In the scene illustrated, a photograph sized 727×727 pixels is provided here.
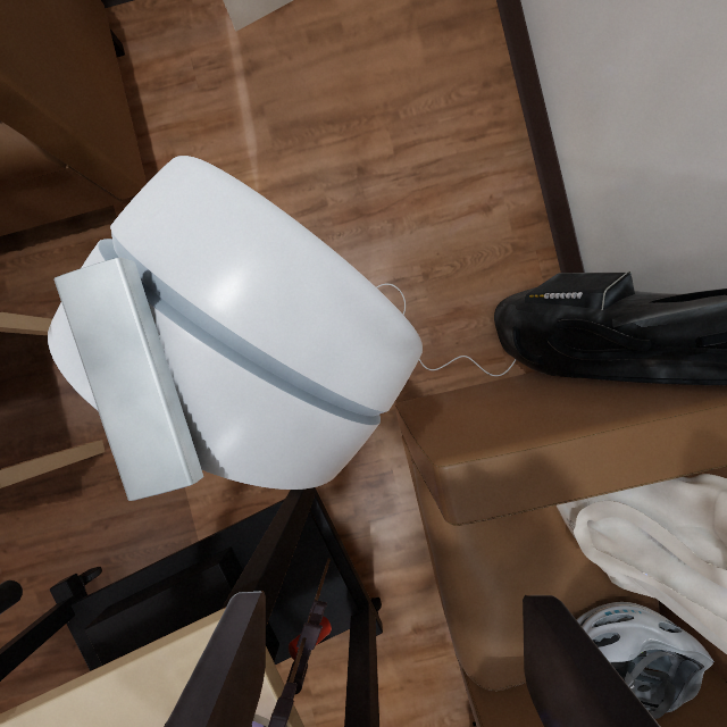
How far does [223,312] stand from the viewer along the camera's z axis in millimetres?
121

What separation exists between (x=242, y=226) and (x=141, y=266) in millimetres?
46

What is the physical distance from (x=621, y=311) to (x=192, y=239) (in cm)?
87.4

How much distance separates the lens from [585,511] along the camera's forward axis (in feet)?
1.910

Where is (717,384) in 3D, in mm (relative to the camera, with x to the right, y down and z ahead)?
(604, 36, 518)

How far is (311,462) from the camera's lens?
159 millimetres

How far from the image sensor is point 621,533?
0.554m

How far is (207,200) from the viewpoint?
0.125 m

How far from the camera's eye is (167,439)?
115mm

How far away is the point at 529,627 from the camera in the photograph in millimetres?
61

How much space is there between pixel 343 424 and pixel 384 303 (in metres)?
0.065

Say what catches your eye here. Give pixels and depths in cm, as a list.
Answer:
- white tower fan (235, 275): 12.1 cm
- golf bag (677, 347): 55.7 cm
- small rectangular block (157, 467): 11.6 cm

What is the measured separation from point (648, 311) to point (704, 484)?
35.6cm

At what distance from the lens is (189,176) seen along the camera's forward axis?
5.19 inches

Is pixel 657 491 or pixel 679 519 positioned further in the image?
pixel 657 491

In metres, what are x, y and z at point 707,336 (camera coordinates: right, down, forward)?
(0.480, -0.037, 0.424)

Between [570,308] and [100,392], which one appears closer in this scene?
[100,392]
